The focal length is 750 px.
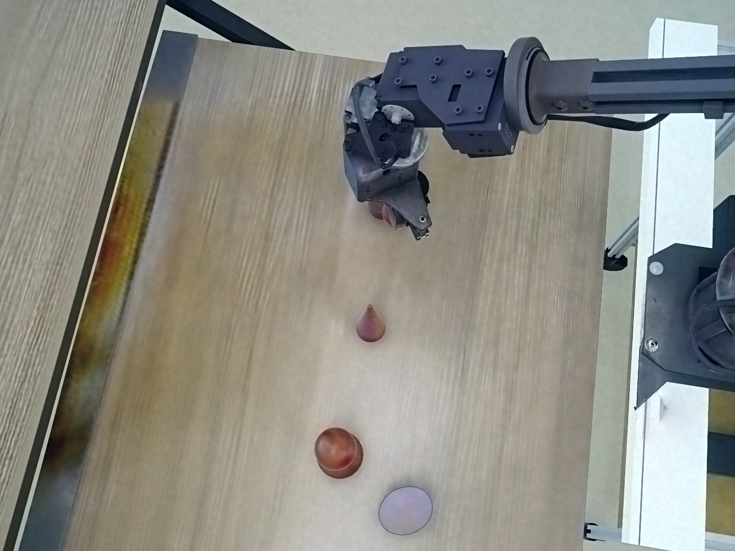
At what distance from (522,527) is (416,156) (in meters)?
0.31

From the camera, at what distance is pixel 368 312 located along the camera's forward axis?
1.935 ft

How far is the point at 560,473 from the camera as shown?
617 mm

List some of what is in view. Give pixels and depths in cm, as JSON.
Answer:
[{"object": "cone", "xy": [367, 322], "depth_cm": 61.0}, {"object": "cylinder", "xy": [407, 515], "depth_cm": 57.2}]

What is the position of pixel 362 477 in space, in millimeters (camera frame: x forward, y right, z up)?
(619, -4, -165)

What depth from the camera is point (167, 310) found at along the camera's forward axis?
662mm

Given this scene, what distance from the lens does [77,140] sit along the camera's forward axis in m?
0.57

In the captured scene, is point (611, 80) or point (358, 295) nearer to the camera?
point (611, 80)

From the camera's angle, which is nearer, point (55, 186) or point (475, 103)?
point (475, 103)

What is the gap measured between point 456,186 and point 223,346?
25.3 centimetres

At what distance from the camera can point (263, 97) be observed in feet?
2.37

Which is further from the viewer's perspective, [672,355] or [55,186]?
[672,355]

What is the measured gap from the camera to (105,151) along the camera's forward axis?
1.858ft

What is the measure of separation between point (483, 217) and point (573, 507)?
258 millimetres

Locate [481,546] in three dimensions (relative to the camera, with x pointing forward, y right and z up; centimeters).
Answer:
(60.2, 9.1, -21.6)

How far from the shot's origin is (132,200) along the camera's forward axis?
68.7 centimetres

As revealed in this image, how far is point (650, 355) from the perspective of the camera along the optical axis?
2.125ft

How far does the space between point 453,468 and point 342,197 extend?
0.26 meters
